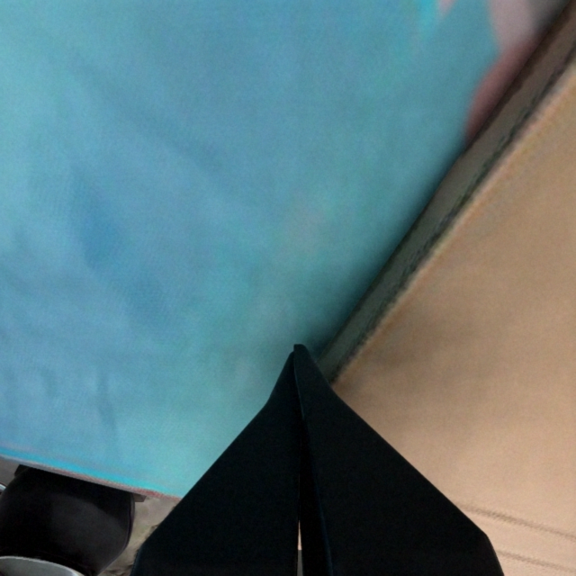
**Question:** depth of the surface at (x=457, y=400) relative to the surface at (x=544, y=46), how much more
**Answer:** About 37 millimeters further away.

**Question:** What's the distance between the surface at (x=408, y=418) and the surface at (x=273, y=424)?
**Answer:** It comes to 59 millimeters.

**Question:** How much distance separates the camera from the surface at (x=273, y=424)?
**Answer:** Close to 78 millimeters.

